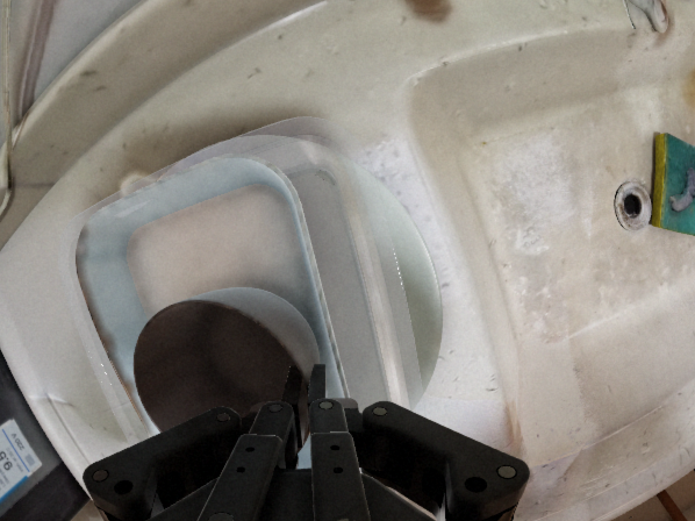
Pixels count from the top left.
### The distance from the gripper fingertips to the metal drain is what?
398 millimetres

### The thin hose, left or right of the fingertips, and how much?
197 millimetres to the left

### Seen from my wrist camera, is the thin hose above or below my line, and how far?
166 millimetres up

